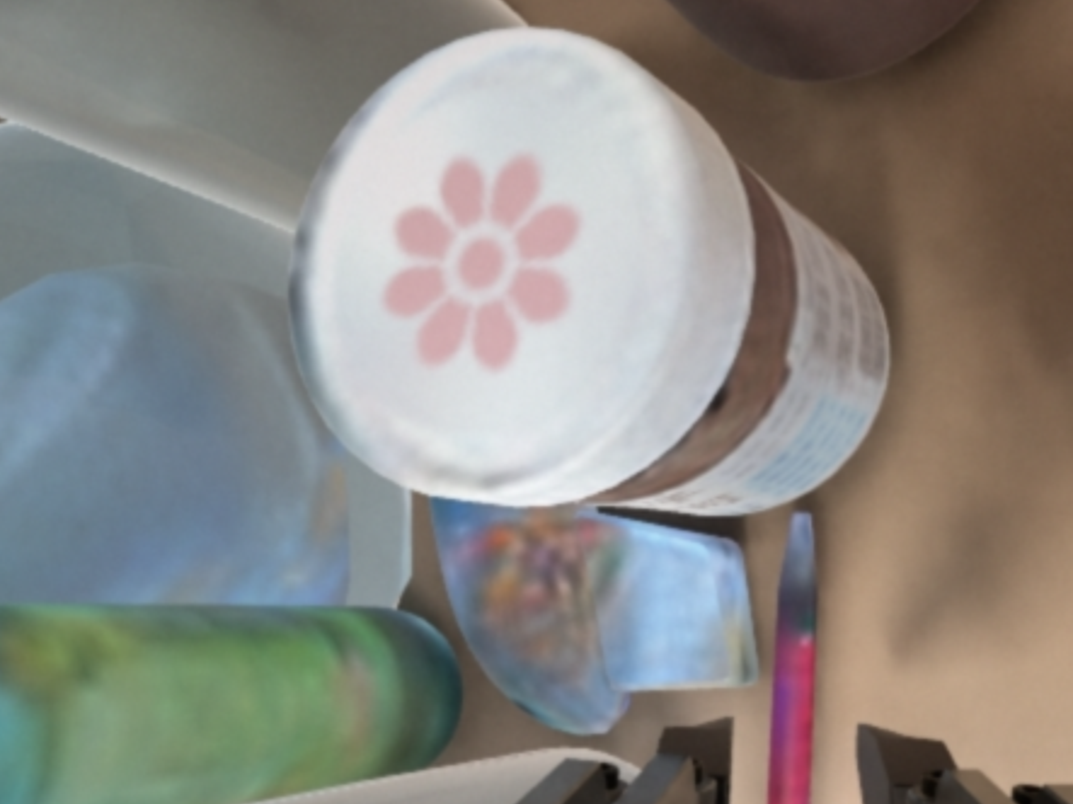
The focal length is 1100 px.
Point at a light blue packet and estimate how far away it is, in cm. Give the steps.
Pixel: (647, 594)
Edges: (656, 525), (680, 690)
Size in the image = √((680 - 656)² + (690 - 525)²) = 167 px
Physical size ≈ 4.0 cm
Depth = focal length · physical size / size in the image = 1100 · 4.0 / 167 = 26.3 cm
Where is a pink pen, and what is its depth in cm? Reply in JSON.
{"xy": [793, 734], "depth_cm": 25.3}
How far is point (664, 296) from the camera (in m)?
0.165
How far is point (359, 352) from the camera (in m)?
0.193
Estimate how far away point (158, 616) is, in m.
0.236
